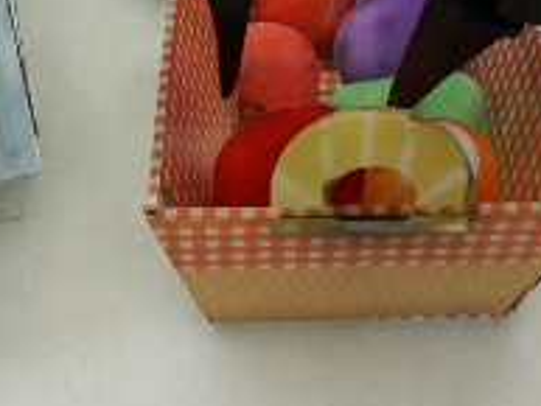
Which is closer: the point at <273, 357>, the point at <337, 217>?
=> The point at <337, 217>.
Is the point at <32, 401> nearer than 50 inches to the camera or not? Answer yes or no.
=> Yes.
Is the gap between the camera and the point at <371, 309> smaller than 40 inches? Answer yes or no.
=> Yes.
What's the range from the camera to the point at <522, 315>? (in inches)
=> About 20.7 inches.
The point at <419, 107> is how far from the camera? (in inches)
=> About 20.9 inches.
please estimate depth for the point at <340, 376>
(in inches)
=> About 19.8 inches.
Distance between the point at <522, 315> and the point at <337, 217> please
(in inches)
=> About 5.4 inches.
